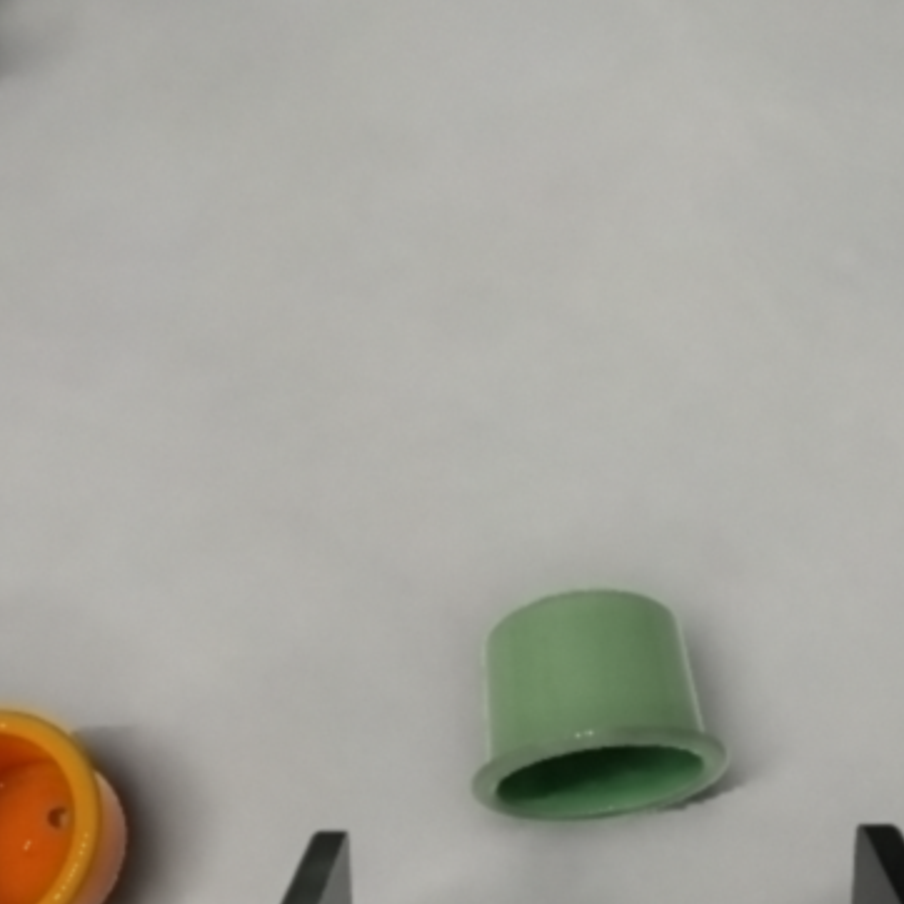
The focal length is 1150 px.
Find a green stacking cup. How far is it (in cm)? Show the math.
Location: (623, 707)
Opposite edges: (484, 705), (696, 705)
Size in the image = 696 − 484 = 212 px
True size ≈ 4.5 cm
Depth = focal length × true size ÷ size in the image = 1150 × 4.5 ÷ 212 = 24.4 cm
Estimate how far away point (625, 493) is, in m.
0.301
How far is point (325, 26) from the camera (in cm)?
36.6
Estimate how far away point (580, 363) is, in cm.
31.7
